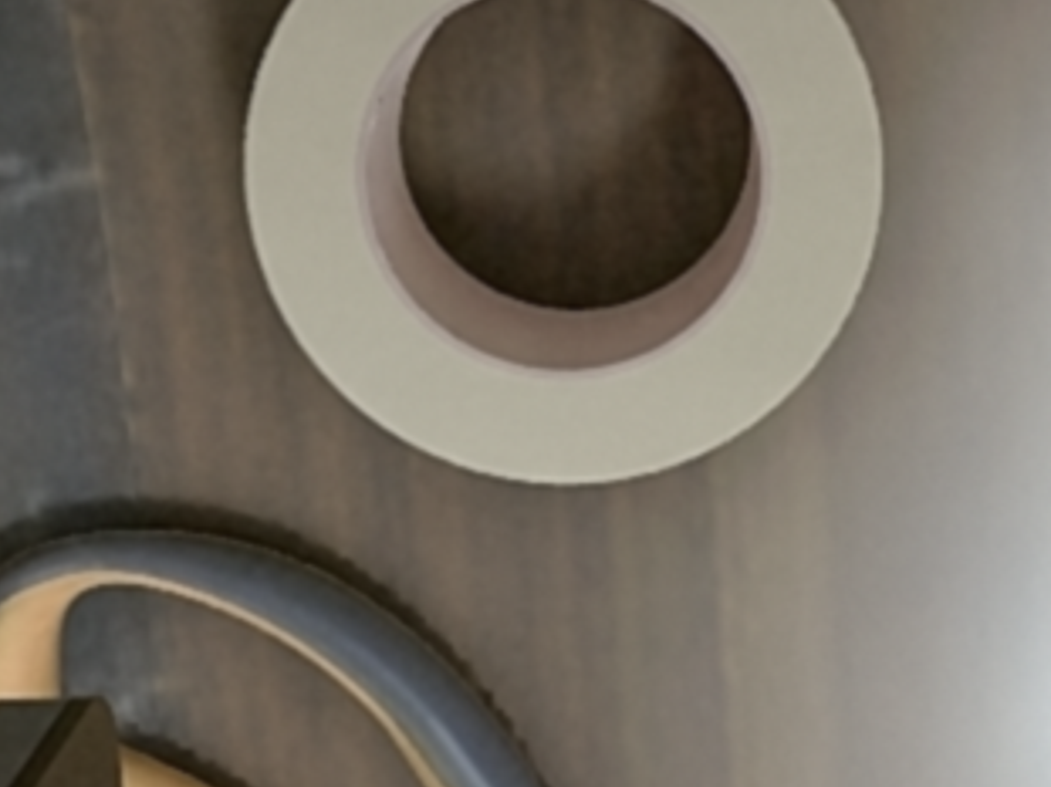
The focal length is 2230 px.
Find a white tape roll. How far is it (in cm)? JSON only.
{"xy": [613, 376], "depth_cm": 22.4}
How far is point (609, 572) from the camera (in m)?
0.257
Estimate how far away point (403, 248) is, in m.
0.232
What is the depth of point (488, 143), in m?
0.247
